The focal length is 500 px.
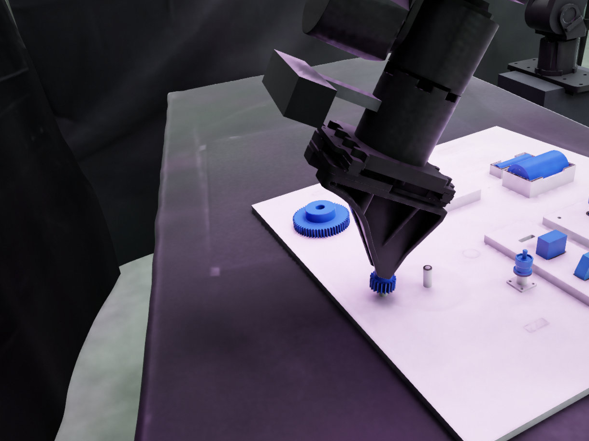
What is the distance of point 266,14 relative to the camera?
1588 millimetres

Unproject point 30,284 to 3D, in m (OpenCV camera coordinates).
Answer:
(-0.682, 0.167, 1.297)

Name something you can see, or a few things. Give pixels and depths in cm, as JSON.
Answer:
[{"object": "small blue round fitting", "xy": [524, 270], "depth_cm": 41.4}, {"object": "blue block", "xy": [553, 244], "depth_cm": 43.2}, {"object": "large blue cylinder", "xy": [535, 170], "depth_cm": 54.4}, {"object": "blue disc gear", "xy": [322, 213], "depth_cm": 53.4}]

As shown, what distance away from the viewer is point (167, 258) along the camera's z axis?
53.7 cm

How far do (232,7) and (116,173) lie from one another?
2.362 feet

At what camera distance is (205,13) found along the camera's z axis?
1.595m

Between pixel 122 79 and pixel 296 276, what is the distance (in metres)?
1.435

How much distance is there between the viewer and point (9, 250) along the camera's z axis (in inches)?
47.83

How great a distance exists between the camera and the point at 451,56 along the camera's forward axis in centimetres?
31.9

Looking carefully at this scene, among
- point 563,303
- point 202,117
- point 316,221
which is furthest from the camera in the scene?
point 202,117

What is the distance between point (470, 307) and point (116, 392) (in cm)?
123.2

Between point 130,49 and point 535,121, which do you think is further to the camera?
point 130,49

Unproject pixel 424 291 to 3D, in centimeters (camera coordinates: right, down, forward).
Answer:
(11.2, 6.1, 43.6)

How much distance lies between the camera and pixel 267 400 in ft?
1.198

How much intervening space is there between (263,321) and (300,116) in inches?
8.17

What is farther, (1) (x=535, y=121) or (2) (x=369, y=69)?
(2) (x=369, y=69)

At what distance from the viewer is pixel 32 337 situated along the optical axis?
1.244 m

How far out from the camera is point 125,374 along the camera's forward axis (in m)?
1.442
